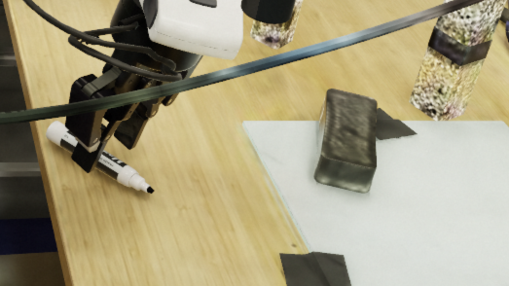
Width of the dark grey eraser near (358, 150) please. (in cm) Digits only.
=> 5.5
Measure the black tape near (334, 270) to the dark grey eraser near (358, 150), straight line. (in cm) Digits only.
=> 14.5
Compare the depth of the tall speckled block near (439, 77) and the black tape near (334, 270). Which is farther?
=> tall speckled block
